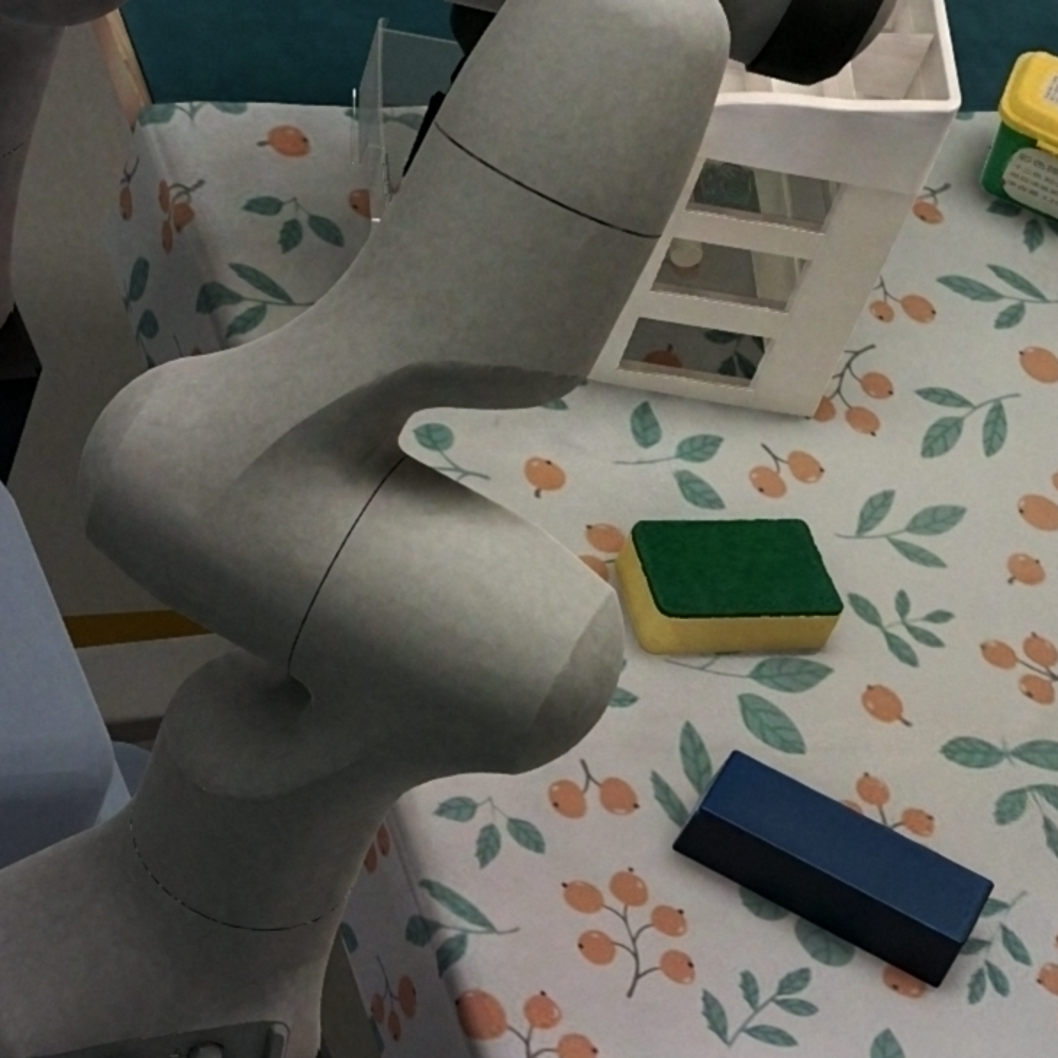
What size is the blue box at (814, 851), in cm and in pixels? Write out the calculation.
Physical size ≈ 15.7 cm
Endpoints: (702, 792), (971, 933)
Size in pixels = √((971 - 702)² + (933 - 792)²) = 304 px
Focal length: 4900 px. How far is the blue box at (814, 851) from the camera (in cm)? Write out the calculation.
Distance = focal length · physical size / size in pixels = 4900 · 15.7 / 304 = 253.1 cm
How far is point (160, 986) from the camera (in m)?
2.27
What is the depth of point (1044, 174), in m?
2.97
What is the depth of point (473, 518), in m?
2.12
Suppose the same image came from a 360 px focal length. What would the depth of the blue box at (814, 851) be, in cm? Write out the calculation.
Distance = focal length · physical size / size in pixels = 360 · 15.7 / 304 = 18.6 cm
